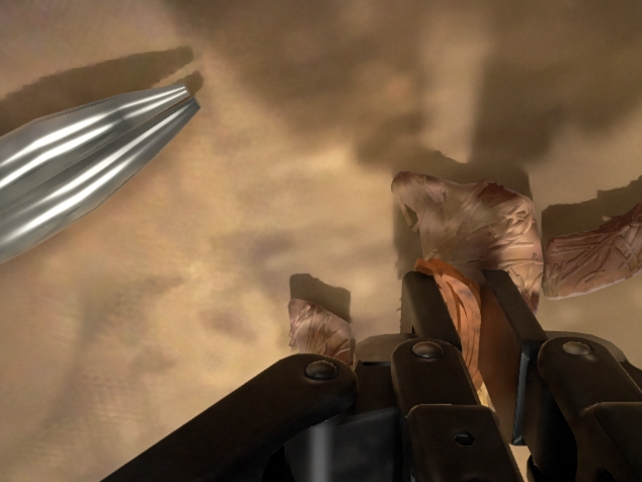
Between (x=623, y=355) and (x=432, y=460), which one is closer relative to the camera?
(x=432, y=460)

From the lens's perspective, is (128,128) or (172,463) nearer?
(172,463)

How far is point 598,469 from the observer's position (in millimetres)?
97

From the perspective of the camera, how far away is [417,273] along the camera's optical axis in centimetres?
16.1

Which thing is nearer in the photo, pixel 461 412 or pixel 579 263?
pixel 461 412

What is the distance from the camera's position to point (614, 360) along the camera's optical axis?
0.118 m

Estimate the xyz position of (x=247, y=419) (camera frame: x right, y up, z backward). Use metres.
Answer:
(-0.010, -0.025, -0.104)

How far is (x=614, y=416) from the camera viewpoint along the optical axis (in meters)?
0.096

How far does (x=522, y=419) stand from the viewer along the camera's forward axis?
0.134m

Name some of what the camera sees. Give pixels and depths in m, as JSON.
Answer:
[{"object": "reddish-brown chunk", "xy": [575, 257], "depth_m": 0.178}, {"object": "snips", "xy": [11, 181], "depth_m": 0.164}]

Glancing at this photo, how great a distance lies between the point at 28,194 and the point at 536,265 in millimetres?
121

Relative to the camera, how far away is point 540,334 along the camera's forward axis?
13.2 cm

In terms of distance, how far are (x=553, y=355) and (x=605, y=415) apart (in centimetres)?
2.3

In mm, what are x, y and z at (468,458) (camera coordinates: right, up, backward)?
(17, -26, -88)

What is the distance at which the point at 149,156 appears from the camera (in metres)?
0.169

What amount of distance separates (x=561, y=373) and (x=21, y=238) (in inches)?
4.82

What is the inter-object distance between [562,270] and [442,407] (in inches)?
3.62

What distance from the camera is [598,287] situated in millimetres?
183
